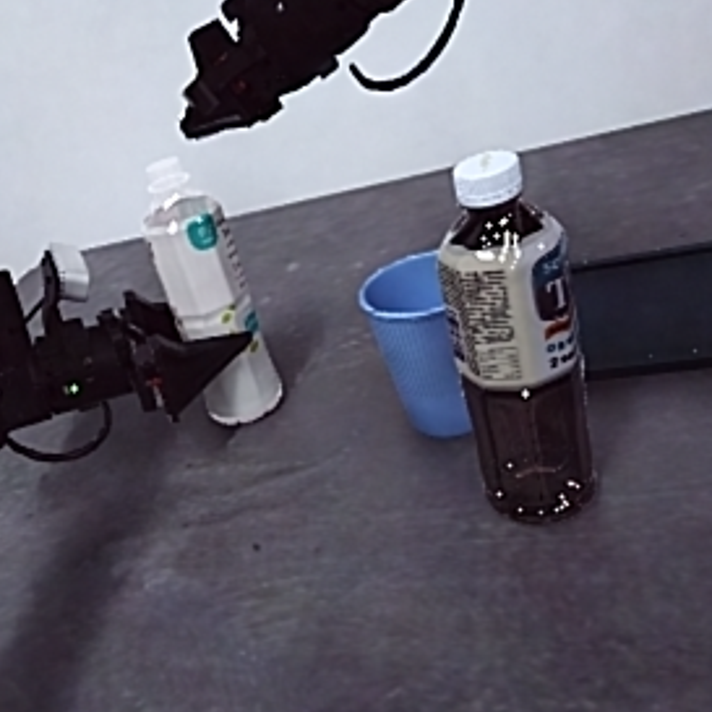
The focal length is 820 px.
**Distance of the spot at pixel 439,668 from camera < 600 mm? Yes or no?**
Yes

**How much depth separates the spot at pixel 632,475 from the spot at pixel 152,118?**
Around 512 mm

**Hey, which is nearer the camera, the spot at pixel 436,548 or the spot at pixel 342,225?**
The spot at pixel 436,548

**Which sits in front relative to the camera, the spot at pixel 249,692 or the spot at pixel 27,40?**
The spot at pixel 249,692

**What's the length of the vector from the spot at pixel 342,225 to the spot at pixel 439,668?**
Around 613 mm

